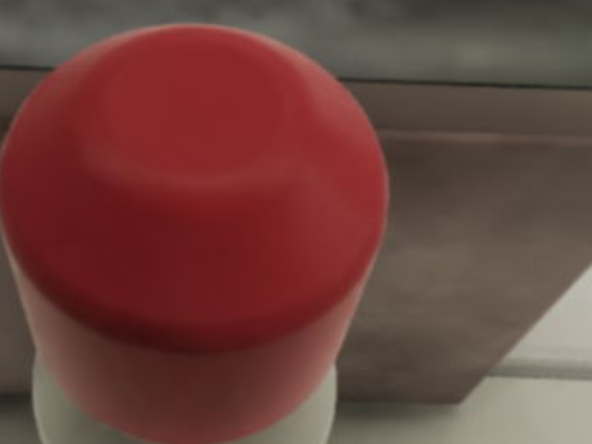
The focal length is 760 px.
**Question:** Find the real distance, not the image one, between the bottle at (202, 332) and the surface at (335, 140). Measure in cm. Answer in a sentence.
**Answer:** The real-world distance between the bottle at (202, 332) and the surface at (335, 140) is approximately 2.6 cm.

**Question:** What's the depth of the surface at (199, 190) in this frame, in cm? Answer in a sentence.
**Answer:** From the lens, the surface at (199, 190) is about 7.7 cm away.

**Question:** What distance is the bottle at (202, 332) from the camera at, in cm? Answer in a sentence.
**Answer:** The bottle at (202, 332) sits 7.8 cm from the camera.

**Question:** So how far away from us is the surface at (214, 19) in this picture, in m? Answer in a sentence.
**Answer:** The surface at (214, 19) has a depth from the camera of 0.143 m.

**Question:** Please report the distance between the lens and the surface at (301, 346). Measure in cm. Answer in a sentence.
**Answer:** The surface at (301, 346) sits 8.8 cm from the camera.

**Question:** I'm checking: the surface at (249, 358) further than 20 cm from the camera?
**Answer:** No.

